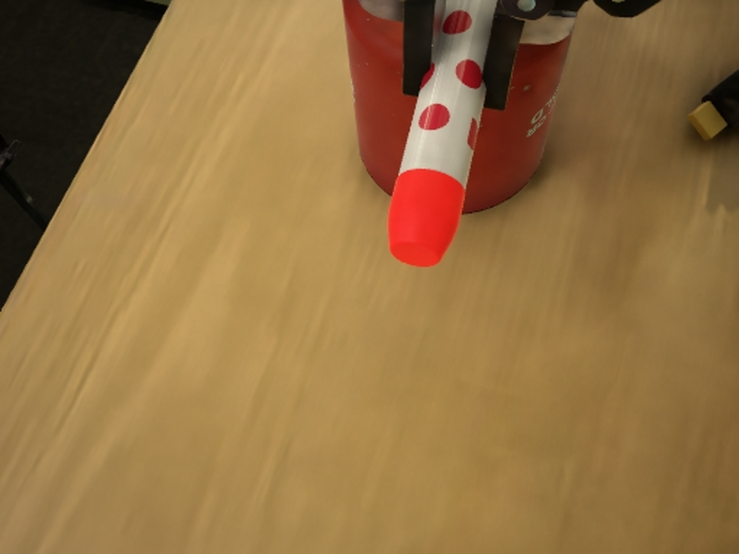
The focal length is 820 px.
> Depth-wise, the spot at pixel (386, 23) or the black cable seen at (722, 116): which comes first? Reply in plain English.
The spot at pixel (386, 23) is in front.
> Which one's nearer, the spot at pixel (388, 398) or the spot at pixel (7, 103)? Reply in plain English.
The spot at pixel (388, 398) is closest.
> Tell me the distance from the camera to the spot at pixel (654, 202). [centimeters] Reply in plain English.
Close to 35.1 centimeters.
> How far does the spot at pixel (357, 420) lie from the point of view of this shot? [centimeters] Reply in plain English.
The depth is 31.7 centimeters.
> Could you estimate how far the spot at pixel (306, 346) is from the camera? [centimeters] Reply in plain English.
Approximately 33.1 centimeters.
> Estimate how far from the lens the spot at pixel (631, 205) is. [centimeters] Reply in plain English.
Maybe 35.1 centimeters.
